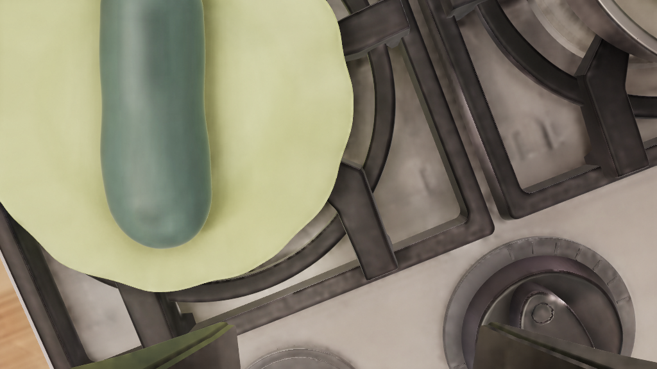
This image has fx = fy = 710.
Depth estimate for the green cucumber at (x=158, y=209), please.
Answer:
The green cucumber at (x=158, y=209) sits about 16.5 centimeters away.
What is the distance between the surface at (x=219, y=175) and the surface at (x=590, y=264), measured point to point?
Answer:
Looks like 11.4 centimeters.
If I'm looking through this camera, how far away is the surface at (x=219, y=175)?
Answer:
18.8 centimeters or so.
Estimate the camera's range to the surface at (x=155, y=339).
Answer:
It's about 19.6 centimeters away.
